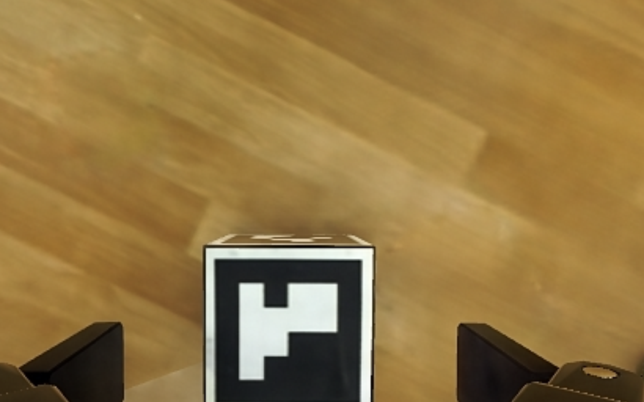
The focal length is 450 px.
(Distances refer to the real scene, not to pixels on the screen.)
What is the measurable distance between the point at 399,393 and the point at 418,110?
12.8 centimetres

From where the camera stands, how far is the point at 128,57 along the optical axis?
0.199 meters

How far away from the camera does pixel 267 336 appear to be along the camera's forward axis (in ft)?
0.475

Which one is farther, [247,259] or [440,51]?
[440,51]

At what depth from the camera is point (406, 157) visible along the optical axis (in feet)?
0.675

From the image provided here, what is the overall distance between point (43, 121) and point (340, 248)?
0.147 metres

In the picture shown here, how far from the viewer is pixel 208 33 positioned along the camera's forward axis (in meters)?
0.201

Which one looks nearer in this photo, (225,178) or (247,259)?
(247,259)

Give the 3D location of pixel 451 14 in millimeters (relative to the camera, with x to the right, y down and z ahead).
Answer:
(56, -81, 208)

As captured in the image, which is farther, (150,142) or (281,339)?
(150,142)

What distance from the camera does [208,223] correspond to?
200mm

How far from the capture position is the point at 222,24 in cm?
20.2

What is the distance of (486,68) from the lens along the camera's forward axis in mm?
209

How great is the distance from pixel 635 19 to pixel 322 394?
0.686 feet

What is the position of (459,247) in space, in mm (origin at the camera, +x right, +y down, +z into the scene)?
(61, 21, 207)

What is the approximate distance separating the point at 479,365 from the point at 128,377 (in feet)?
0.528

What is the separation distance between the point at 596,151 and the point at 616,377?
0.540 ft

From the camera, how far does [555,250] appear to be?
20.9 centimetres

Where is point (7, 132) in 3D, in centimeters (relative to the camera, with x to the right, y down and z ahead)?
(-14.0, -3.0, 19.5)

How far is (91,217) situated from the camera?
19.7cm

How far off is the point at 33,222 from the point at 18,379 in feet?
0.505
